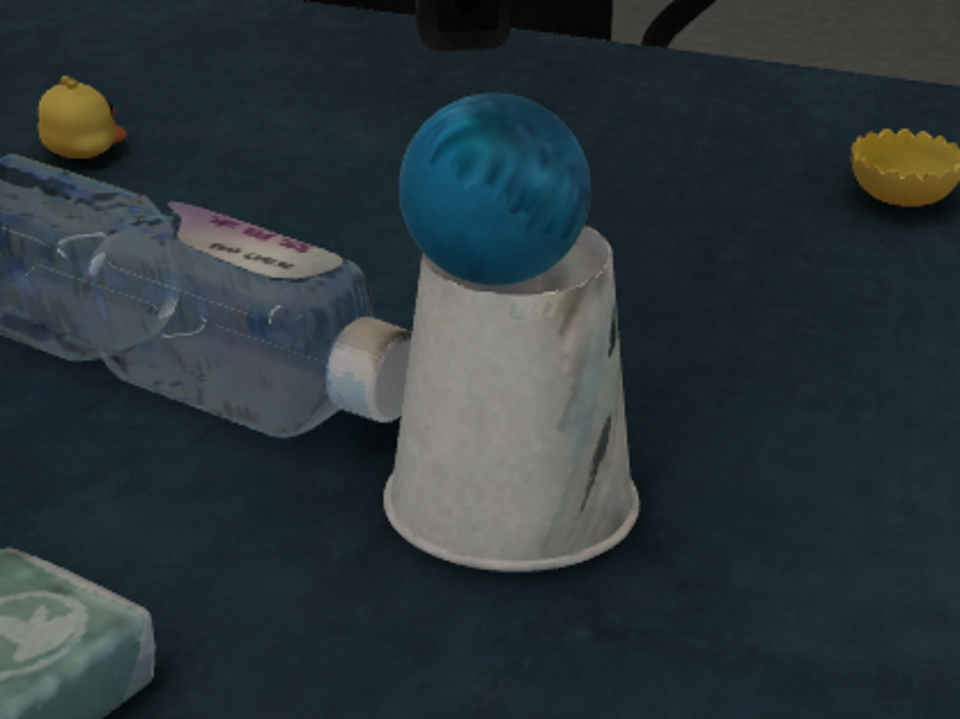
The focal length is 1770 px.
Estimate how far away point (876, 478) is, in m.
0.55
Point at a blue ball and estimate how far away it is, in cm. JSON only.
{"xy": [501, 187], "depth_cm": 45.2}
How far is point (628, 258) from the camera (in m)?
0.67
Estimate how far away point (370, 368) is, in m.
0.53
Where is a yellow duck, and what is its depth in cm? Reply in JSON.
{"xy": [79, 134], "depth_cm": 70.7}
